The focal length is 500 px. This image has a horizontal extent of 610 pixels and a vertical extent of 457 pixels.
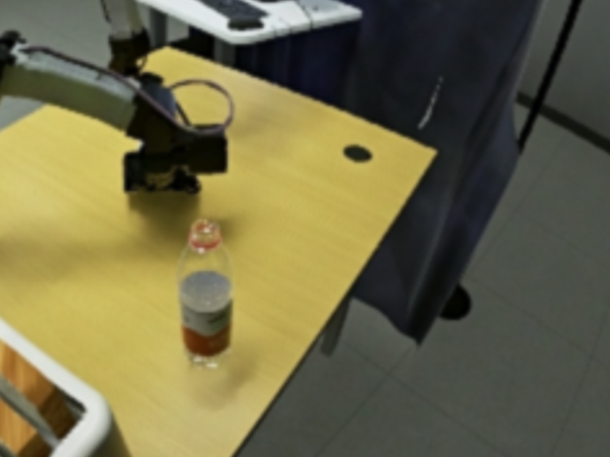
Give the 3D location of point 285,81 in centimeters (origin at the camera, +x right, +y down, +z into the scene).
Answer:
(-8.8, -67.2, 220.7)

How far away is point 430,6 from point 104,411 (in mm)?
1377

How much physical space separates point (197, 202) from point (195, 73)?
512mm

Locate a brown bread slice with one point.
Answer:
(9, 370)

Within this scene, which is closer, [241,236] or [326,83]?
[241,236]

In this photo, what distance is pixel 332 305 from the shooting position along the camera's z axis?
2.348ft

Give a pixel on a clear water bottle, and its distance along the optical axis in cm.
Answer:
(200, 295), 50.2 cm

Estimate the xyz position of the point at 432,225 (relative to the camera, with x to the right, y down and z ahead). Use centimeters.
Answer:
(39.3, -0.8, 149.6)

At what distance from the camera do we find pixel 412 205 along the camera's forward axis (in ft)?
5.343

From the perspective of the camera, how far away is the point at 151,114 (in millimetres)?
609

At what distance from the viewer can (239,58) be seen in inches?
94.74

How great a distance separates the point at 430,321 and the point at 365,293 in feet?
0.982

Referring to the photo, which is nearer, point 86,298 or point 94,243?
point 86,298

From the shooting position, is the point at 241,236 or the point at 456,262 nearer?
the point at 241,236

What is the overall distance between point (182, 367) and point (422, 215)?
3.674 ft

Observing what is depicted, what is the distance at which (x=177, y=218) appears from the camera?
0.806 metres

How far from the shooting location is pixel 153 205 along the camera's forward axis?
821mm

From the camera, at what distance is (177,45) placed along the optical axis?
211.9 centimetres

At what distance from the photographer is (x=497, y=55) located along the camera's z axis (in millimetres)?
1140
